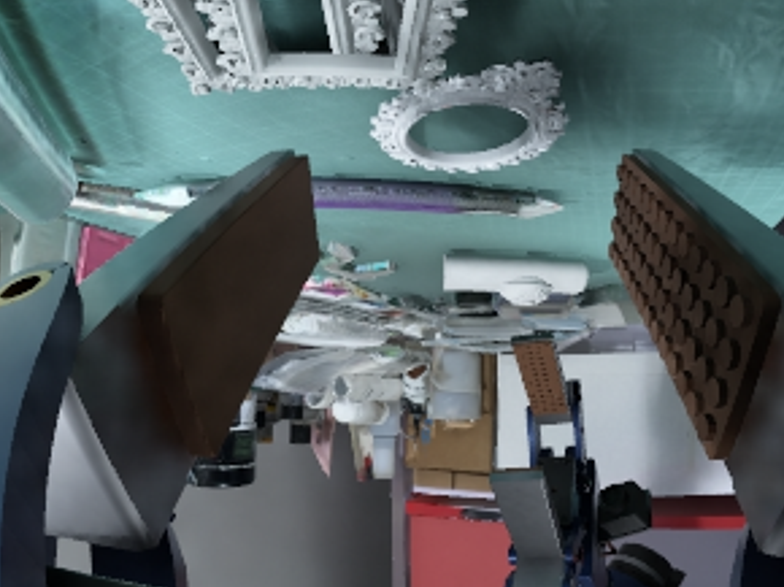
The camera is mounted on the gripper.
On which side, left or right, of the fingers is the spot at pixel (252, 152)?

left

Euclidean distance, fingertips → the spot at pixel (477, 139)?

roughly 42mm

Project the fingertip-to-spot at pixel (569, 106) vector onto the approach axis: how long is it?

roughly 27mm

How far forward along the approach axis does the spot at pixel (252, 152) sit relative to the gripper's fingertips?

roughly 45mm

For alignment with the spot at pixel (569, 106), would you move the gripper left or right?

right

